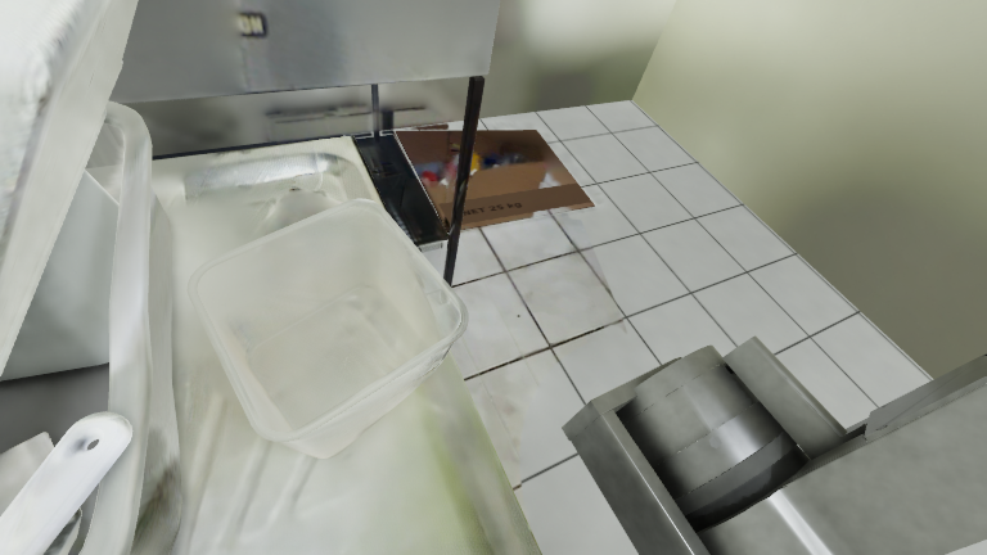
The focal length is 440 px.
> Tell me the distance between the translucent plastic box at (298, 320) and the white handled utensil at (25, 535).
19.7 centimetres
> Check whether the width of the translucent plastic box at (298, 320) is under 23 centimetres.
Yes
> Estimate how far from the lens the translucent plastic box at (298, 320) is.
35.5 centimetres
> Looking at this photo, what's the depth of the white handled utensil at (25, 535)?
17.0 centimetres
